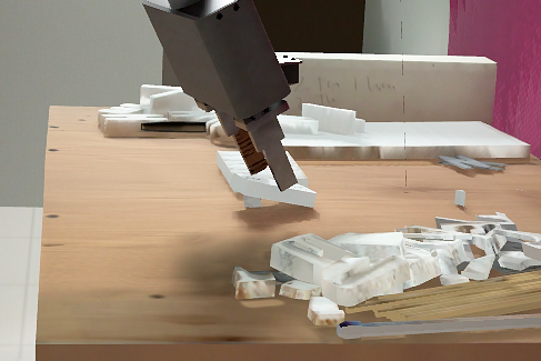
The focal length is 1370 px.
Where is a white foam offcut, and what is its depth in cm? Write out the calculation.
Position in the image: (319, 313)
Edge pixels: (307, 311), (342, 311)
Apparent size = 342 − 307 = 35 px
Real size ≈ 2.1 cm
Depth = focal length × real size / apparent size = 1370 × 2.1 / 35 = 82.2 cm
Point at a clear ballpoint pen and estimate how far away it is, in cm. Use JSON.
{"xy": [359, 328], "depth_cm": 79.6}
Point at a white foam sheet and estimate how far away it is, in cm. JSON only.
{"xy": [427, 133], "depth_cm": 139.7}
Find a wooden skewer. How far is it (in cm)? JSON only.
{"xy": [387, 312], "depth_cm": 83.3}
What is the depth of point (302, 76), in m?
1.484
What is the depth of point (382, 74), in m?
1.495
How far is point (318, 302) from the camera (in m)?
0.848
